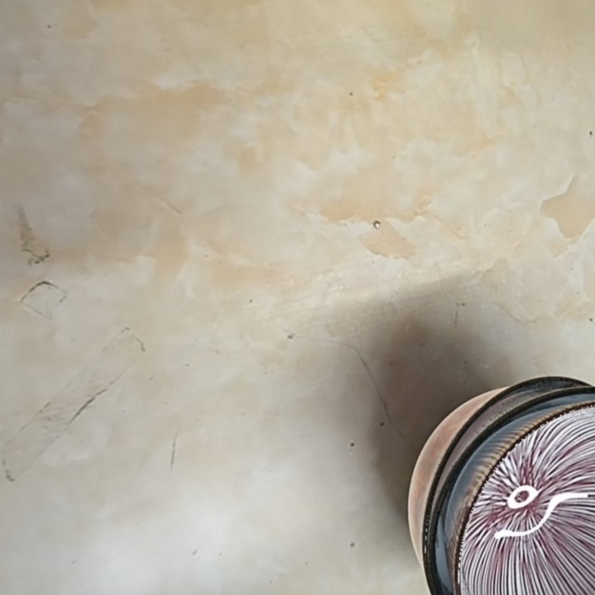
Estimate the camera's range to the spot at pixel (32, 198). 22.0 centimeters
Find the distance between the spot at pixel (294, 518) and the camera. 25.3 centimeters
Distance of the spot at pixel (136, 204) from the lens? 23.1 centimeters
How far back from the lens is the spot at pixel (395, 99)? 26.8 centimeters
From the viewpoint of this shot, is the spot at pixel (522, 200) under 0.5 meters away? Yes
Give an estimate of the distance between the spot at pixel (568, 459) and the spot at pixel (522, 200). 13.2 centimeters
